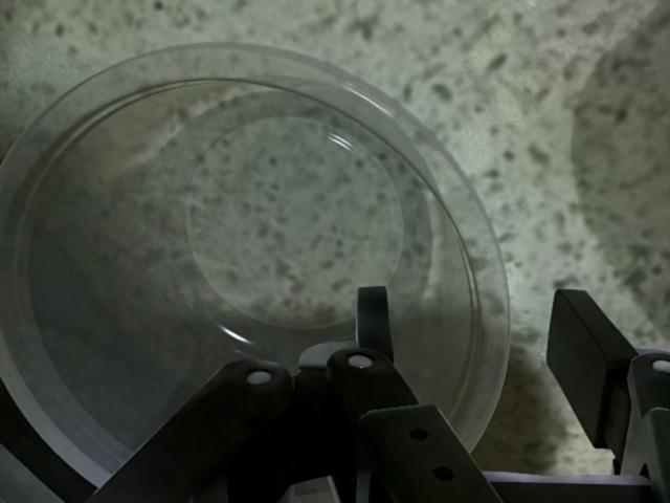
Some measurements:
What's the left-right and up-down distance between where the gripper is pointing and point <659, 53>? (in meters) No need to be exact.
Right by 0.06 meters; up by 0.06 meters
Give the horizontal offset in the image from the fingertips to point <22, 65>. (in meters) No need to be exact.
Left by 0.14 meters
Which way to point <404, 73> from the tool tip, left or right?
Left
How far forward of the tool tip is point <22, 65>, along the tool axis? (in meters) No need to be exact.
0.08 meters
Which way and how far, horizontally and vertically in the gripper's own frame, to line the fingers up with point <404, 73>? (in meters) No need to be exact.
Left by 0.01 meters; up by 0.06 meters
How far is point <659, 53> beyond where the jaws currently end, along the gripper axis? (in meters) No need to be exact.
0.05 meters
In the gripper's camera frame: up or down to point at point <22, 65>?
Up
